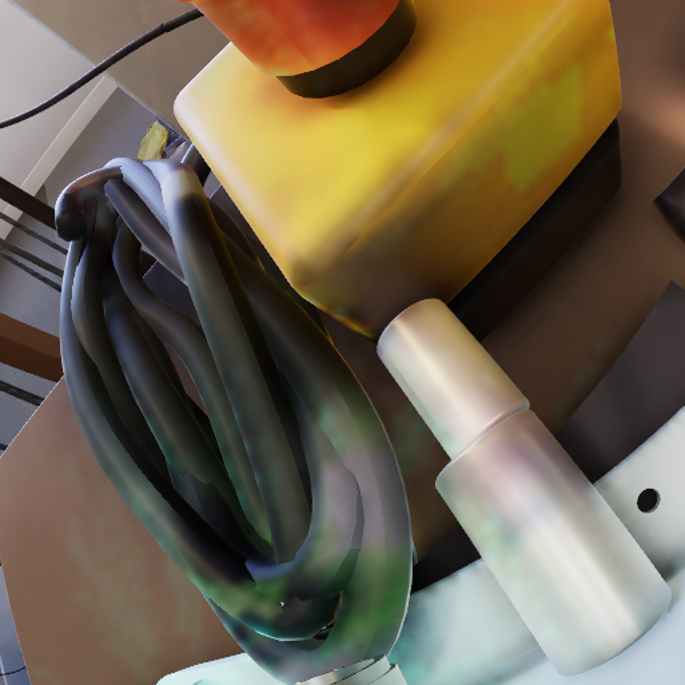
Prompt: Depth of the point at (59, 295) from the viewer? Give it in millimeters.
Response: about 1402 mm

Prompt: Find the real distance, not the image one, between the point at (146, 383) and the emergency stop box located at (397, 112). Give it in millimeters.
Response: about 94 mm

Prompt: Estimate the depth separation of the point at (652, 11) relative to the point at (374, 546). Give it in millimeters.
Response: about 33 mm

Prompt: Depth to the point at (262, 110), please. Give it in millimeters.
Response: about 81 mm

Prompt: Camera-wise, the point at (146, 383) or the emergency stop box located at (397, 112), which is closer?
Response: the emergency stop box located at (397, 112)

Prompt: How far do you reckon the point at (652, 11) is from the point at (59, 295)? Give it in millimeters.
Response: about 1657 mm

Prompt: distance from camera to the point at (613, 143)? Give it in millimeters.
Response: about 88 mm

